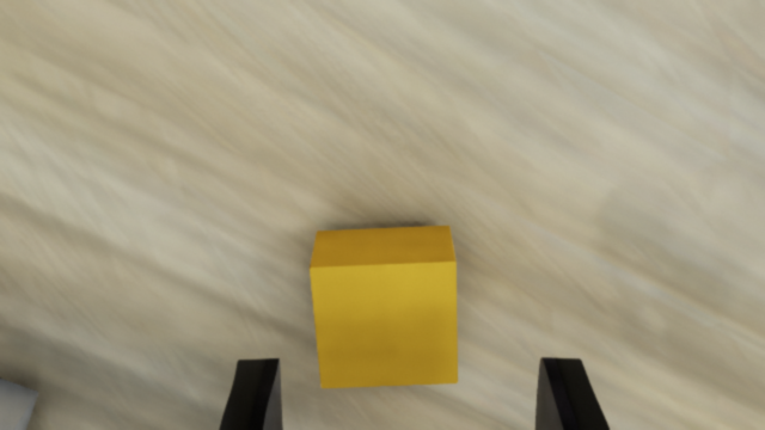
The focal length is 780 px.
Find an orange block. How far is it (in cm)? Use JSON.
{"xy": [404, 342], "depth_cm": 17.7}
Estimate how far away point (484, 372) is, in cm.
20.9
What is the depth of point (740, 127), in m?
0.18
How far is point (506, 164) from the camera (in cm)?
18.5
